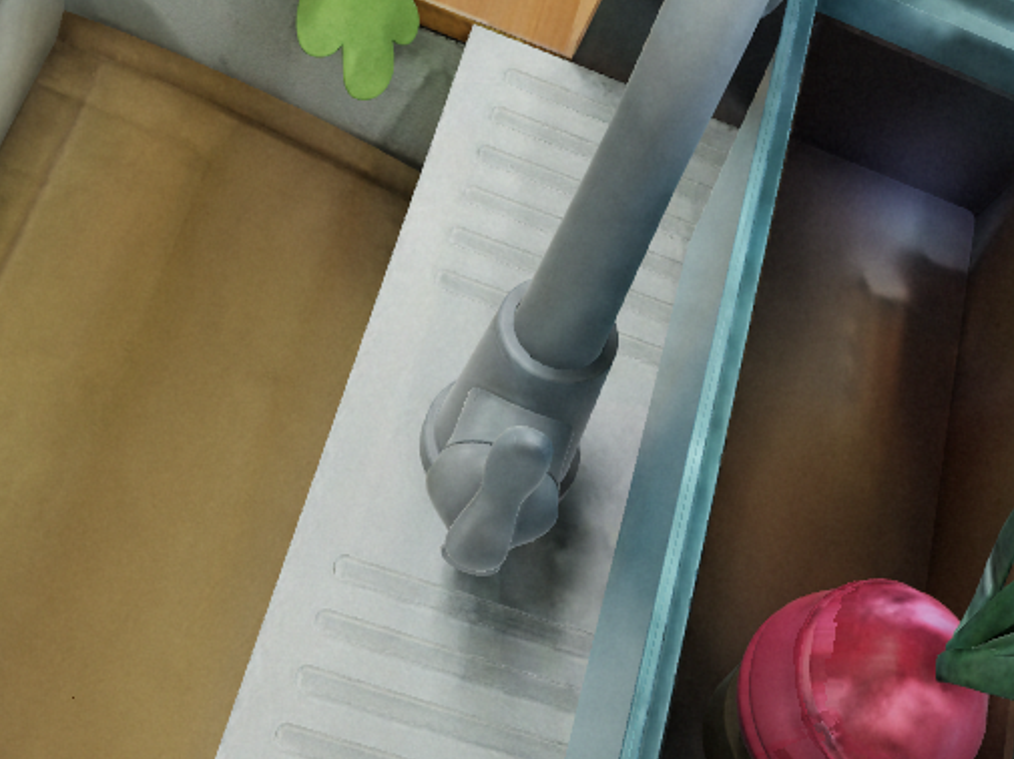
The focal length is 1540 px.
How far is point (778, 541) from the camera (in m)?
0.380
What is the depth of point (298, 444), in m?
0.575
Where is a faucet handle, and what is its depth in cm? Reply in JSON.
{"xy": [482, 531], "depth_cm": 40.5}
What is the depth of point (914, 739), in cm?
30.3
